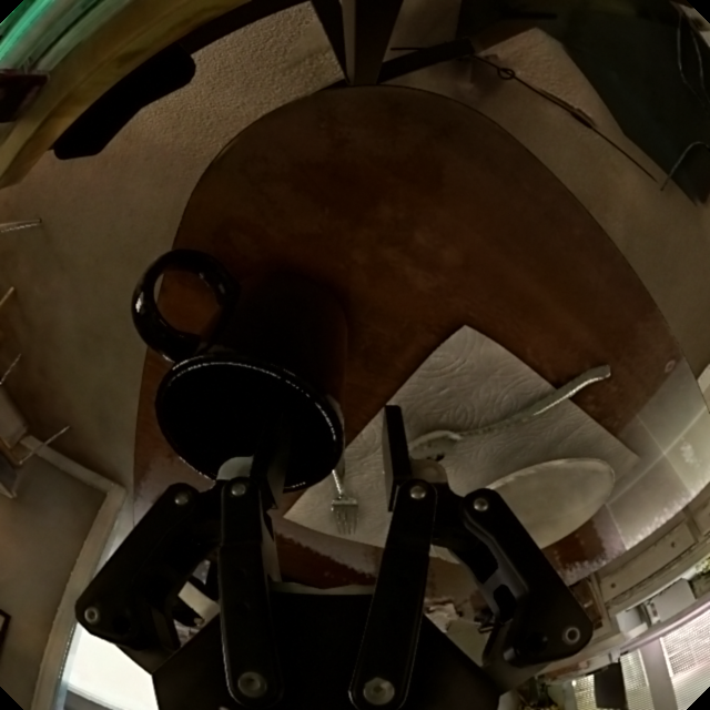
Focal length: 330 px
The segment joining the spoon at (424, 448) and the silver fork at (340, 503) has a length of 0.111 m.
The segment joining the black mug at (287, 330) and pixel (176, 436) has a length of 0.073 m.
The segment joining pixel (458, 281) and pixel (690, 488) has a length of 0.726 m.
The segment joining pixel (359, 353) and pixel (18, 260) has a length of 1.670 m.
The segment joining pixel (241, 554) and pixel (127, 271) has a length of 1.235 m.
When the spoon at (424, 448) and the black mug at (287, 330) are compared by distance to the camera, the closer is the black mug.
